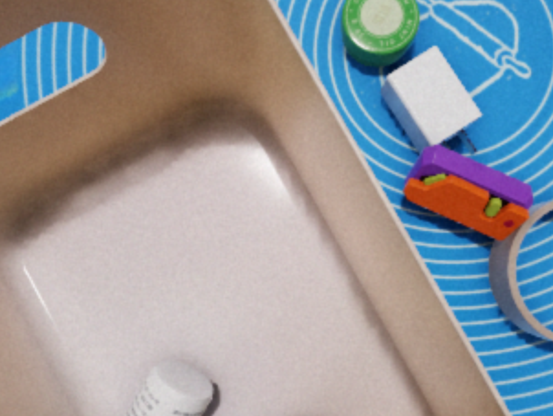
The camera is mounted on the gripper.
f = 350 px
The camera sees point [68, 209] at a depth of 23.0 cm.
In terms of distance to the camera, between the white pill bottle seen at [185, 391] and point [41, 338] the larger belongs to point [41, 338].
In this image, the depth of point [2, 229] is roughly 22.2 cm.
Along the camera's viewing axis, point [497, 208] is 17.5 cm out.
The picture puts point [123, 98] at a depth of 19.5 cm.
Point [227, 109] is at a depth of 22.5 cm.
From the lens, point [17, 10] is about 14.1 cm away.
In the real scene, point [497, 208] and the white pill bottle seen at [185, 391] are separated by 19.0 cm, point to point.
